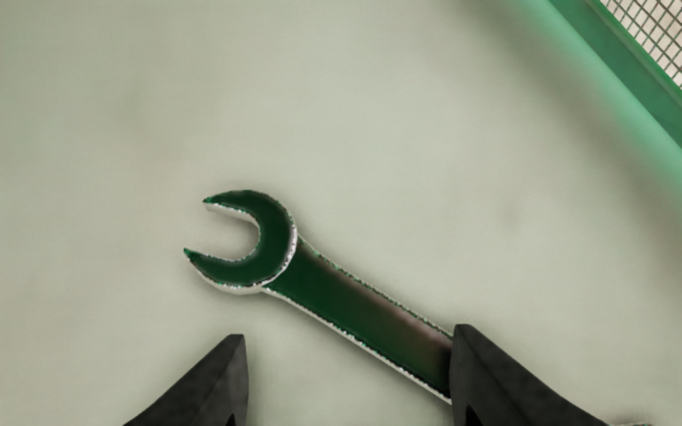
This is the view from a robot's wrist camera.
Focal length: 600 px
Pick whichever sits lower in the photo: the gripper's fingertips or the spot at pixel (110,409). the spot at pixel (110,409)
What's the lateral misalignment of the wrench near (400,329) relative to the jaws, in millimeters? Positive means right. +11
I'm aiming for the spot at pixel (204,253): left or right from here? left
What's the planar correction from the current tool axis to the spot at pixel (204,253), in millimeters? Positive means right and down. -31, -10
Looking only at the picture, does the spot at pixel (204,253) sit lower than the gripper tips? no
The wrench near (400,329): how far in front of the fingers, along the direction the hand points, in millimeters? 7
